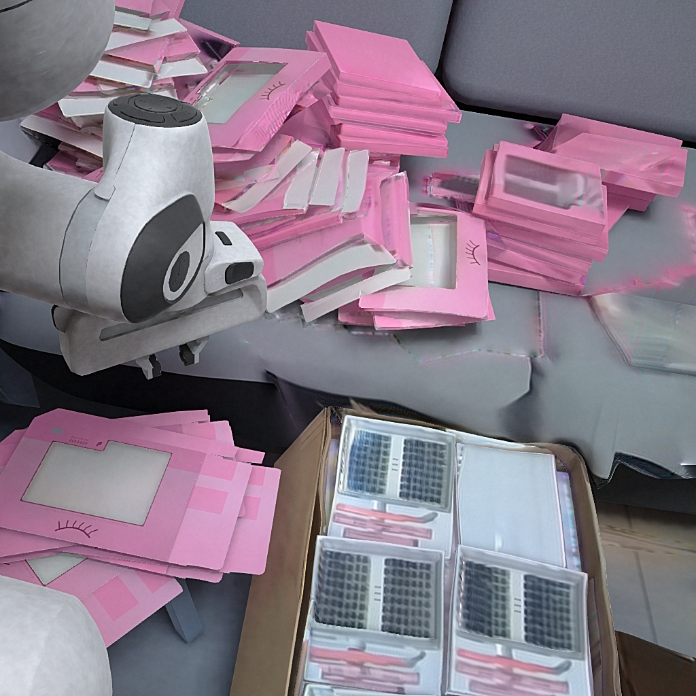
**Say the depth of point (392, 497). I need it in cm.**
It's roughly 94.8 cm from the lens.

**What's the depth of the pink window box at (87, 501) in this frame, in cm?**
Estimated at 91.0 cm.

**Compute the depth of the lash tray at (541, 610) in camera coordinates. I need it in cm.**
I'd estimate 85.7 cm.

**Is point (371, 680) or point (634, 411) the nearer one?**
Point (371, 680) is the nearer one.

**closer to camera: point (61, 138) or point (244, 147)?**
Point (244, 147) is in front.

